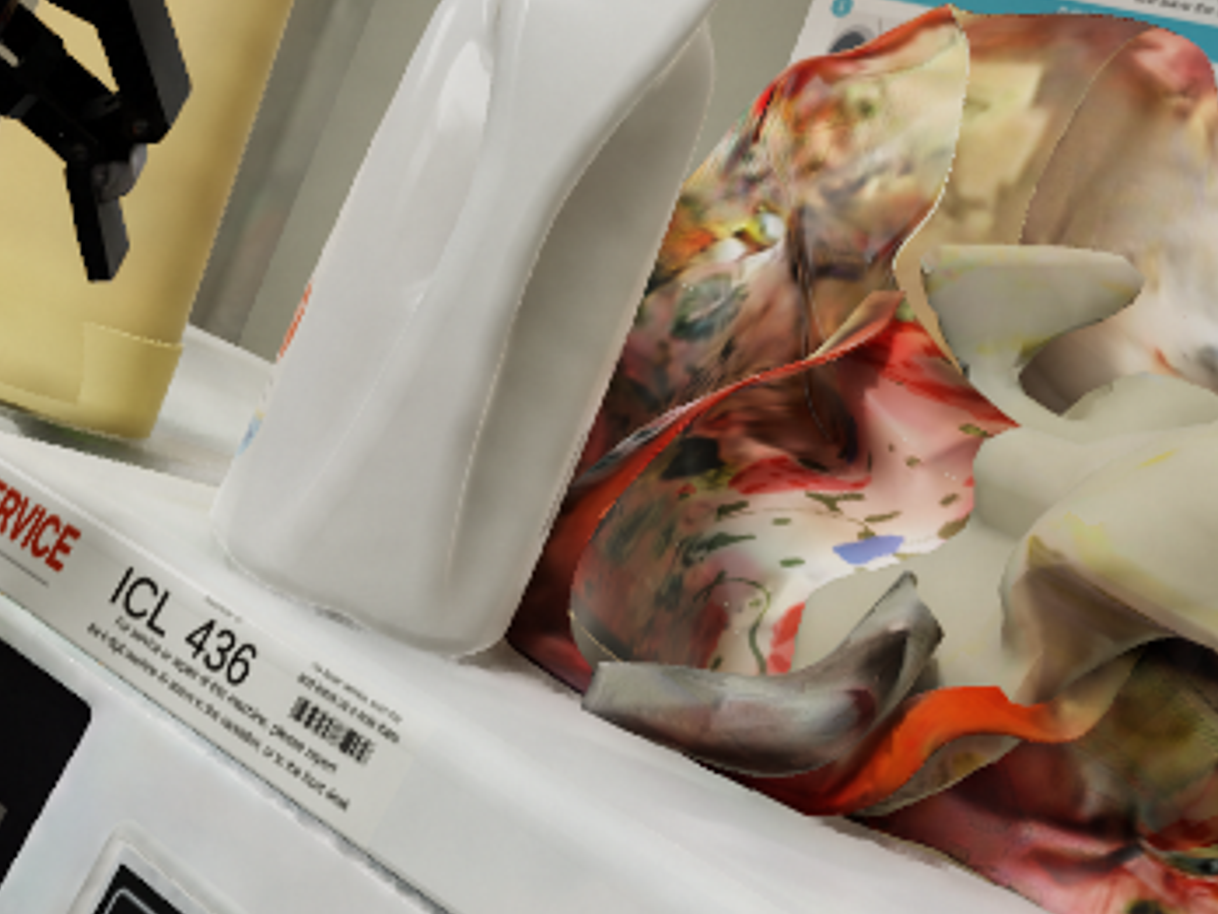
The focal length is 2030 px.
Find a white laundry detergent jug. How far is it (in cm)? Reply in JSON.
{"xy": [484, 400], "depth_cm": 59.0}
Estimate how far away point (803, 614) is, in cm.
65.2
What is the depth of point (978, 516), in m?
0.659
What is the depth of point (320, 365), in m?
0.624
